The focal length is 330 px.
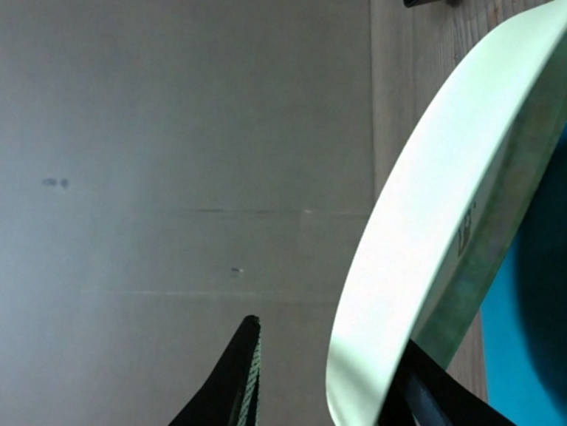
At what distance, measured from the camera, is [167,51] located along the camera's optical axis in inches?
22.49

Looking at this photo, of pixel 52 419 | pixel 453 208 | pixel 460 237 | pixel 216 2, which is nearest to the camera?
pixel 453 208

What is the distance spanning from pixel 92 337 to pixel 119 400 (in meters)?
0.104

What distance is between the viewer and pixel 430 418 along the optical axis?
6.3 cm

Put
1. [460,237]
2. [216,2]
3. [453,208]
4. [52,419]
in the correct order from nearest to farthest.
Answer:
[453,208] → [460,237] → [52,419] → [216,2]

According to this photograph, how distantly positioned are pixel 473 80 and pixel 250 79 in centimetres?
54.6

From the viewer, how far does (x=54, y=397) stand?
19.98 inches

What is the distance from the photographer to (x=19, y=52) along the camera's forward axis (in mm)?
562

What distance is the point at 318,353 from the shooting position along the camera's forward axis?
52.8 centimetres

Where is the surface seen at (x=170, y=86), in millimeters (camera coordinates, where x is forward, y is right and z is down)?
(565, -192, -215)

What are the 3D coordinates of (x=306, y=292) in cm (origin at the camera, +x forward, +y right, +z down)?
(53.7, 3.8, 12.9)

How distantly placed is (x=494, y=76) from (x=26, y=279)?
654mm

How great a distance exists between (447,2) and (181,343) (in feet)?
1.841

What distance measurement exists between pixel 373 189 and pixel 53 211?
0.526 metres

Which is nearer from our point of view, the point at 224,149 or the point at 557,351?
the point at 557,351

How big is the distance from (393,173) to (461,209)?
0.068 feet

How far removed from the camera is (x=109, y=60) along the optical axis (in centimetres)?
56.6

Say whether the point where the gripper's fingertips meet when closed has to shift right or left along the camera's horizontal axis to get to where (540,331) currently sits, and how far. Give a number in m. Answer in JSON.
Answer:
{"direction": "right", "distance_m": 0.137}

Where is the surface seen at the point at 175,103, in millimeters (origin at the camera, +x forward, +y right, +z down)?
(562, -183, -185)

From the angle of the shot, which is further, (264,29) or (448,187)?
(264,29)

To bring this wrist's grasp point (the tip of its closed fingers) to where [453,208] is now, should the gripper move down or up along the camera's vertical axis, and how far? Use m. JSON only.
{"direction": "up", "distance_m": 0.038}

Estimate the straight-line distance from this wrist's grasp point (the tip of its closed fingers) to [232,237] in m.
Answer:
0.447

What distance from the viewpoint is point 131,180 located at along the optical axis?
1.791 feet

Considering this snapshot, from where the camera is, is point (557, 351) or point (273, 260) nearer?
point (557, 351)

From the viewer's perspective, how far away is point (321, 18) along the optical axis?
1.926 feet

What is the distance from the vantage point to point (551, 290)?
0.595 ft

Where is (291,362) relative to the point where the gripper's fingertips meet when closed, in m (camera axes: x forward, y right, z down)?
(0.420, 0.003, 0.199)
